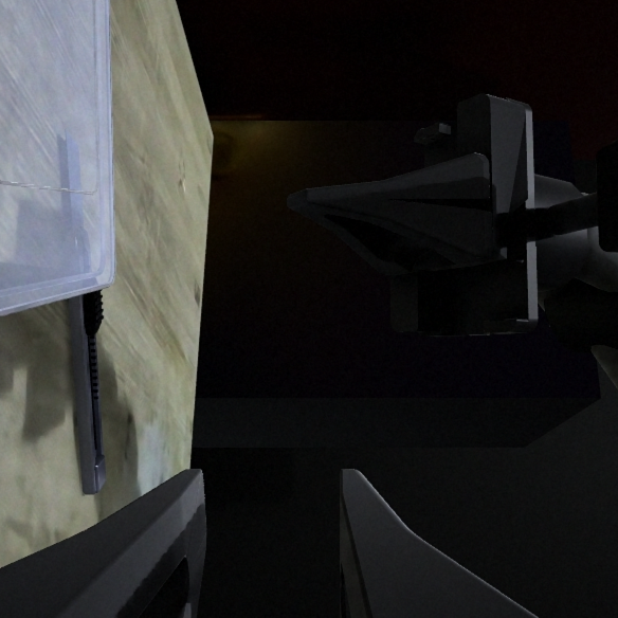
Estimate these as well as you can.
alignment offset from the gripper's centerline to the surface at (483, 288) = 0.08 metres right; 0.05 metres down.
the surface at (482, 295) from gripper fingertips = 0.24 metres.
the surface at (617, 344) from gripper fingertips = 0.31 metres.
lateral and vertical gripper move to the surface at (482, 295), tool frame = 0.08 metres right; 0.05 metres down.
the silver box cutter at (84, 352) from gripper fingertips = 0.32 metres.
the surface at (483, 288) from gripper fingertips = 0.24 metres.
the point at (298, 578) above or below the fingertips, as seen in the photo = Below.
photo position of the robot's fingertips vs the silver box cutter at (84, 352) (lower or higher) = Lower.
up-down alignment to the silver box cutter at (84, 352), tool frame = 0.10 metres down.
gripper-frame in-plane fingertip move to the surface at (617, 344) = 0.15 metres right; 0.09 metres down.
